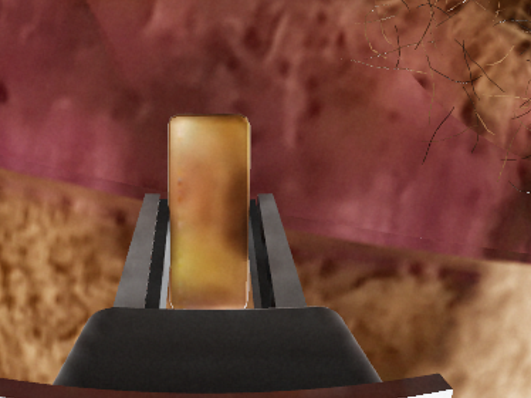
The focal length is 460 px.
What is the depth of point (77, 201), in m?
0.21
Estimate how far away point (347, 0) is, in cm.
20.0
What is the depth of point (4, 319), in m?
0.21
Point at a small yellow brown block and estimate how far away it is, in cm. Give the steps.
Location: (212, 175)
Opposite edges: (170, 211), (248, 211)
Apparent size = 248 − 170 = 78 px
Physical size ≈ 2.0 cm
Depth = focal length × physical size ÷ apparent size = 460 × 2.0 ÷ 78 = 11.8 cm
